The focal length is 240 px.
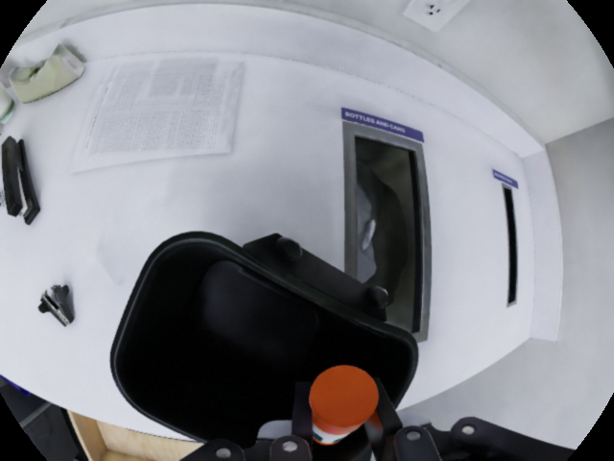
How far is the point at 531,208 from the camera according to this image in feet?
1.73

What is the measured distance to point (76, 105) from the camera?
0.720 feet

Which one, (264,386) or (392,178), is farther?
(392,178)

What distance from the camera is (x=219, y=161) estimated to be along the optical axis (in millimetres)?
284

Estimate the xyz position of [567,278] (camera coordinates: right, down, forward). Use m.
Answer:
(0.779, 0.142, 0.396)

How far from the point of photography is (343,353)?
0.22 meters

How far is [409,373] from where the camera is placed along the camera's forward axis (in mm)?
142

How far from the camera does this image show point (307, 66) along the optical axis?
13.43 inches

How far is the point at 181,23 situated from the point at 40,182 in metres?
0.32

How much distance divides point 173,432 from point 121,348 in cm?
26.5

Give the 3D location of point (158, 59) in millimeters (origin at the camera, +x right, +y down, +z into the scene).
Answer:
(-244, -282, 269)

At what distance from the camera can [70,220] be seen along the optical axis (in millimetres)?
212

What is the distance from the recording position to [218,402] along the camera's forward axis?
142 mm

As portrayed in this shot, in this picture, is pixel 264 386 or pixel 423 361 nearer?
pixel 264 386

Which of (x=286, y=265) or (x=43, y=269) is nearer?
(x=286, y=265)

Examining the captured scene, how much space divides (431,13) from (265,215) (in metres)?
0.39

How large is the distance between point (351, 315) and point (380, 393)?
55mm
